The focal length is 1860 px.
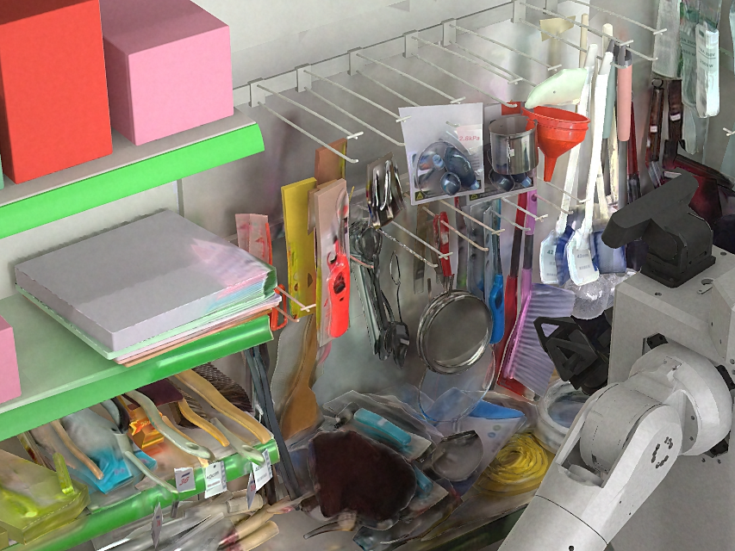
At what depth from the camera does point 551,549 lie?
7.780 feet

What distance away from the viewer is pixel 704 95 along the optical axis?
3.519 meters

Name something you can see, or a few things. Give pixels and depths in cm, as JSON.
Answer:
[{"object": "white handled brush", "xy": [557, 267], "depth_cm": 350.7}, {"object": "flat pack", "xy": [92, 292], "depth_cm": 295.7}, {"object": "round mesh sieve", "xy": [453, 325], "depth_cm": 346.6}]

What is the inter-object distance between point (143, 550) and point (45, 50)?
1.068 meters

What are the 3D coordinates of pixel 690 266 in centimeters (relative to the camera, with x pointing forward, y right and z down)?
(254.2, 44.3, -1.2)

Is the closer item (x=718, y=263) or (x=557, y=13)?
(x=718, y=263)

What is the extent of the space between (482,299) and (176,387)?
63.7cm

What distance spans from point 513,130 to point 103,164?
76.7 centimetres

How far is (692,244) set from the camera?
2523 millimetres

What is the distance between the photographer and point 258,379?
3.262 metres

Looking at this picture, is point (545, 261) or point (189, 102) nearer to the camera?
point (189, 102)

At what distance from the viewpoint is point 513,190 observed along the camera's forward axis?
10.588 feet

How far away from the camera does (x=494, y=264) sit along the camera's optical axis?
3474mm

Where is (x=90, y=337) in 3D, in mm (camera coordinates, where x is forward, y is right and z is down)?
(2911, -433, 98)

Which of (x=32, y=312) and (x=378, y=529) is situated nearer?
(x=32, y=312)

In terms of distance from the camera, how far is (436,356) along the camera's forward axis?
346.0cm

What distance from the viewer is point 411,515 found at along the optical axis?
339.1 centimetres

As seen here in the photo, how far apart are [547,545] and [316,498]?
1.068 meters
